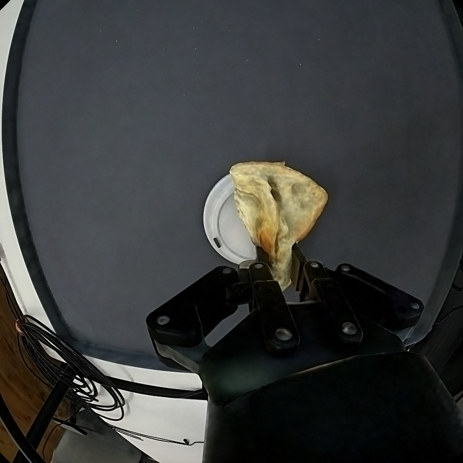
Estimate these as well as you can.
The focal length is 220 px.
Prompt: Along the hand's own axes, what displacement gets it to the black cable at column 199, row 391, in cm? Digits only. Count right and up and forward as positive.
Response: [-8.8, -28.1, 3.3]

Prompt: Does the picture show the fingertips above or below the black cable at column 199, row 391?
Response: above

